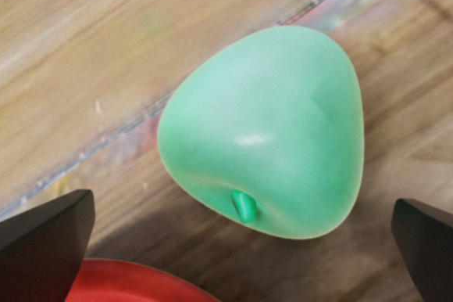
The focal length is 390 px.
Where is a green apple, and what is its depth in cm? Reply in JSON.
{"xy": [244, 149], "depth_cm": 10.2}
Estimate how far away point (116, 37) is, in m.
0.22
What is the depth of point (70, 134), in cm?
20.7
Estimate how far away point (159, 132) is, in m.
0.13
